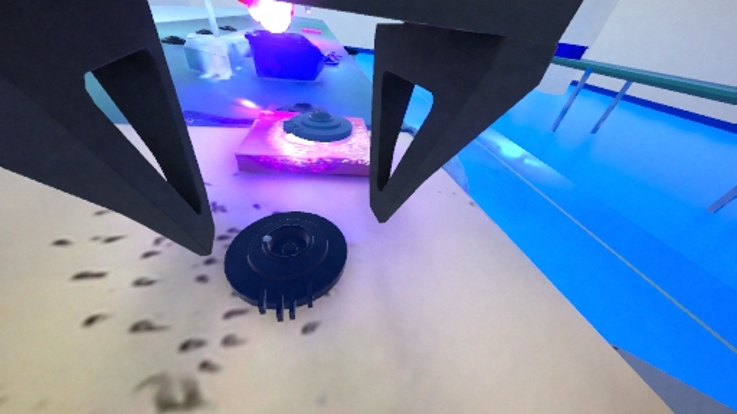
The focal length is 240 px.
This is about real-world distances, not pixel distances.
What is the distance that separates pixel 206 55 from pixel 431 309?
1.501 ft

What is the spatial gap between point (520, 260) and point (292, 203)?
0.135 meters

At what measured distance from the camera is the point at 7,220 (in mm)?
112

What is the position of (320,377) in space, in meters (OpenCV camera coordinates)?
(-0.016, 0.056, 0.078)

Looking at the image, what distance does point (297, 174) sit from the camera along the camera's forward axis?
0.171 m

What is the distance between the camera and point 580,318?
0.351 feet

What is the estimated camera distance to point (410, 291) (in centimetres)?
10.8

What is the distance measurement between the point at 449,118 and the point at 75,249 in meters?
0.162

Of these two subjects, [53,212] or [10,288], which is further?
[53,212]

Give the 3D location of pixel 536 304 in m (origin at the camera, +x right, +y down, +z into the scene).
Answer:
(0.078, 0.045, 0.110)

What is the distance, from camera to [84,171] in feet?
0.136

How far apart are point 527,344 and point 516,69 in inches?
3.96

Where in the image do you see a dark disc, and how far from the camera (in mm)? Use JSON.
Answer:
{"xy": [305, 125], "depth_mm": 191}

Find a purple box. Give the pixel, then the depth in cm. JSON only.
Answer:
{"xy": [294, 62], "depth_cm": 38.3}

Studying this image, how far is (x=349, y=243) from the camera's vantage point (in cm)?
12.6

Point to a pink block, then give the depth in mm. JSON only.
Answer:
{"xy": [303, 154], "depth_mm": 169}

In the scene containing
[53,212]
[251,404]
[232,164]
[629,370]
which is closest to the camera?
[251,404]

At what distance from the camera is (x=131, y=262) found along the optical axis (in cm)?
10.3

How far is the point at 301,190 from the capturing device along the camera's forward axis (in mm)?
157

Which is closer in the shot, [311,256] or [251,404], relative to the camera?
[251,404]
